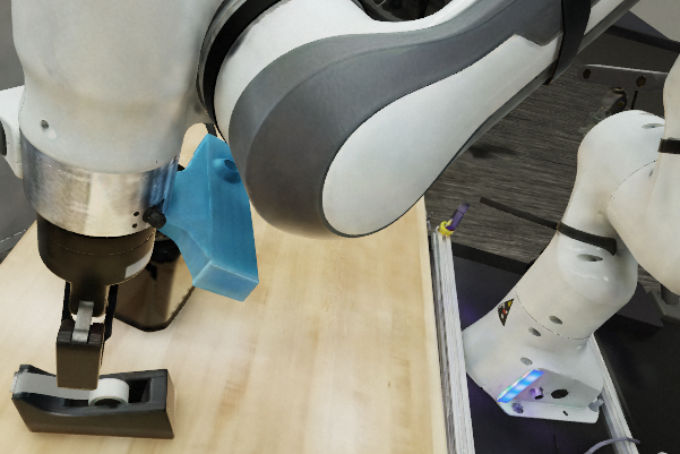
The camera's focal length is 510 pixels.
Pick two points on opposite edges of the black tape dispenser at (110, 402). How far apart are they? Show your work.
True size ≈ 15.6 cm
Endpoints: (11, 398), (176, 405)
Size in the image = √((176 − 11)² + (405 − 398)²) = 165 px
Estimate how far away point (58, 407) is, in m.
0.491
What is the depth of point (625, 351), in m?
0.906
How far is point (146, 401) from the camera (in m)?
0.507
